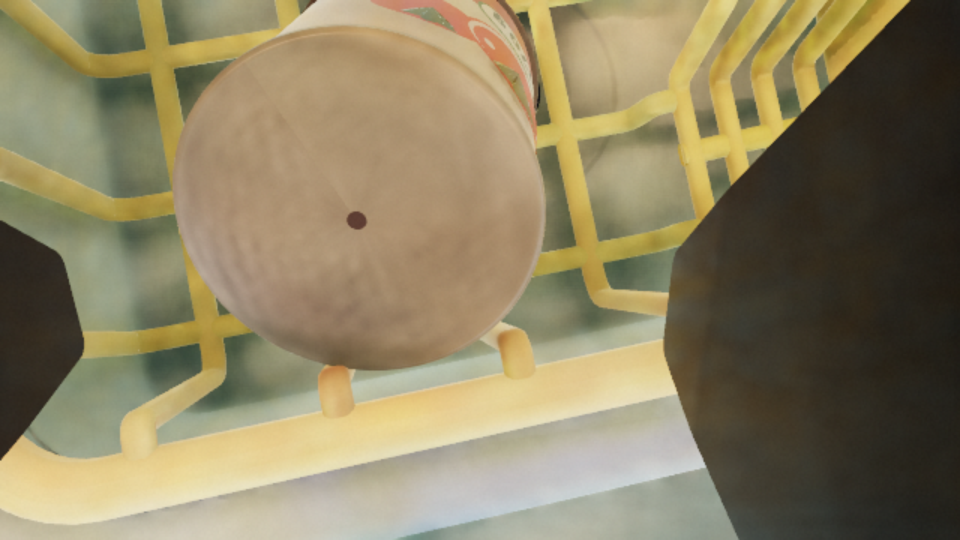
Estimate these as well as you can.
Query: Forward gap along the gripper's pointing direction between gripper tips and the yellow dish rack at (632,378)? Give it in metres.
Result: About 0.019 metres.
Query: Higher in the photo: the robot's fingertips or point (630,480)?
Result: The robot's fingertips.
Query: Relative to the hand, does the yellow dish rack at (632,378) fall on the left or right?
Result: Right.
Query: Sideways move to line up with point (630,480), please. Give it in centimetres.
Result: Right 3.3 centimetres.
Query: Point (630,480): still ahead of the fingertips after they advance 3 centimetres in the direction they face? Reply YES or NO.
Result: NO.
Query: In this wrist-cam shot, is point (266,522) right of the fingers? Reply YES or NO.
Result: NO.
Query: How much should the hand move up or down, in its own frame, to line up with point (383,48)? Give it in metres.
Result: Up 0.021 metres.
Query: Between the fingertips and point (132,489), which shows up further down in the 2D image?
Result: Point (132,489).
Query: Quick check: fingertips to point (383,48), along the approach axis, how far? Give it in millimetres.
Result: About 20 millimetres.
